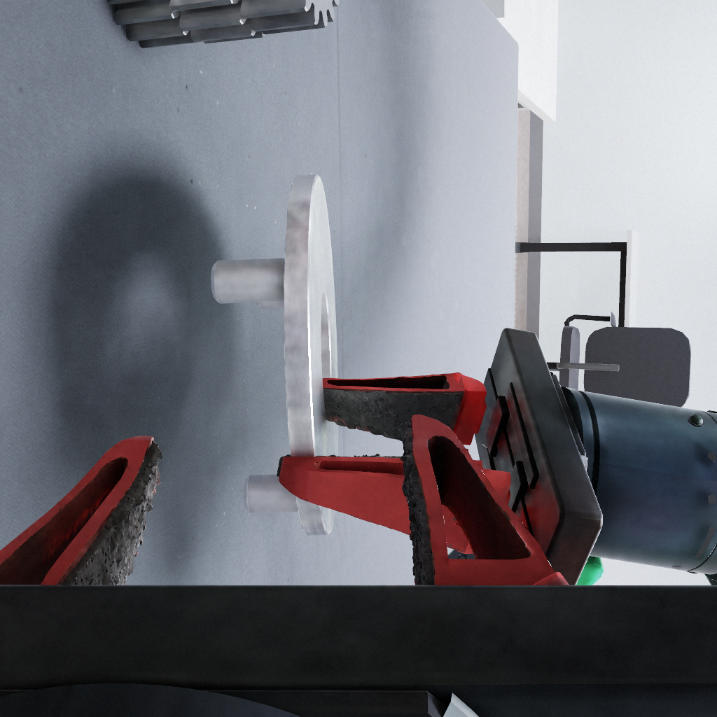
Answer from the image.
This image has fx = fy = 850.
The distance from the silver carrier plate at [309, 234] to the surface at [43, 190] is 92 mm.
The segment joining the surface at [5, 440] and the surface at [302, 156] has a length of 255 mm.
The surface at [547, 629] and the silver carrier plate at [309, 234] differ in depth, and the closer of them is the surface at [547, 629].
Between the surface at [99, 309] and the surface at [302, 156], the more distant from the lens is the surface at [302, 156].
The actual distance between the surface at [438, 199] and the surface at [24, 681] is close to 692 mm.
The surface at [24, 681] has a depth from the camera of 62 mm.
